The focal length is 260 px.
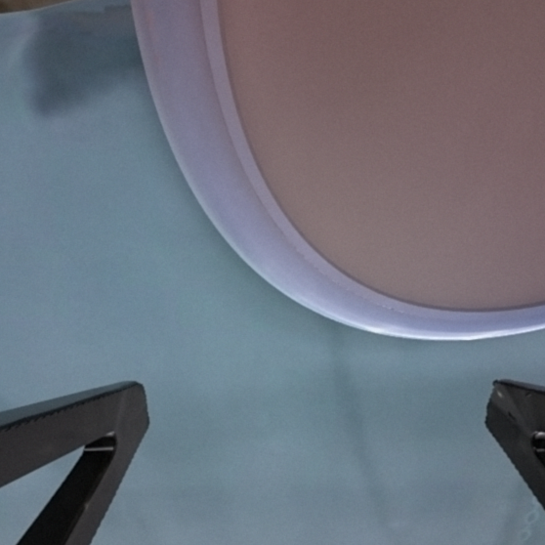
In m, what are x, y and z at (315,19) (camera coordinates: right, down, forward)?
(0.012, -0.062, 0.068)

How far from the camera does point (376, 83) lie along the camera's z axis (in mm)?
72

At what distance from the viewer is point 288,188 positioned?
8.7 cm

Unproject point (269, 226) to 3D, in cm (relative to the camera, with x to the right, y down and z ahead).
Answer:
(0.0, -1.5, 9.4)

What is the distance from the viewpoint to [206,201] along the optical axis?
105 millimetres

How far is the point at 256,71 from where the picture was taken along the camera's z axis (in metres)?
0.075

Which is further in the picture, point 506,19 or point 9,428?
point 506,19

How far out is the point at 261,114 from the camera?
7.9 centimetres

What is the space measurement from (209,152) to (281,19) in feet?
0.124

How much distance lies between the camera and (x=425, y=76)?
0.070m

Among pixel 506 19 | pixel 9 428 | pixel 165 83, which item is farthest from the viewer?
pixel 165 83

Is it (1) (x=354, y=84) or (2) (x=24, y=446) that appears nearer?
(2) (x=24, y=446)

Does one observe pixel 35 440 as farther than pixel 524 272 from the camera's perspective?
No

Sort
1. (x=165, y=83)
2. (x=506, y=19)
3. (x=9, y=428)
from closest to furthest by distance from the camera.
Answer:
1. (x=9, y=428)
2. (x=506, y=19)
3. (x=165, y=83)

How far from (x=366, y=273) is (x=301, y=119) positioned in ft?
0.183

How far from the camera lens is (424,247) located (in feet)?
0.295

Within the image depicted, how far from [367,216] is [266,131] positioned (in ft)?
0.136

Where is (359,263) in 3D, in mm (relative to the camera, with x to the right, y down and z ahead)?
(33, -3, 95)

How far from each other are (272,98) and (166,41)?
0.032 metres

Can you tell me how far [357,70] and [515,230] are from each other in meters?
0.071

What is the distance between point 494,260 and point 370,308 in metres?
0.046

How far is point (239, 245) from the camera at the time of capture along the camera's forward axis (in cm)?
11.0

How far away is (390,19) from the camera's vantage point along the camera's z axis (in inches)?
2.62
